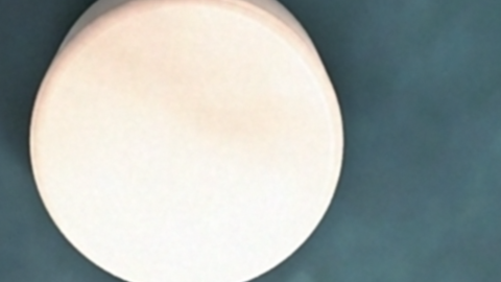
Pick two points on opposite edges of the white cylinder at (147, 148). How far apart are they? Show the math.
Real size ≈ 5.4 cm
Edge pixels: (41, 197), (324, 68)
Apparent size = sqrt((324 - 41)^2 + (197 - 68)^2) = 311 px
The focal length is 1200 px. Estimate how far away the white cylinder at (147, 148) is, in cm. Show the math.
Distance = focal length * real size / apparent size = 1200 * 5.4 / 311 = 20.8 cm
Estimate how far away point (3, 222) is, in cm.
23.9
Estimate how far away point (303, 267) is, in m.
0.243
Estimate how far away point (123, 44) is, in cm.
19.9
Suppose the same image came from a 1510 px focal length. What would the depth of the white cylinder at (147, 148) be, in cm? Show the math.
Distance = focal length * real size / apparent size = 1510 * 5.4 / 311 = 26.2 cm
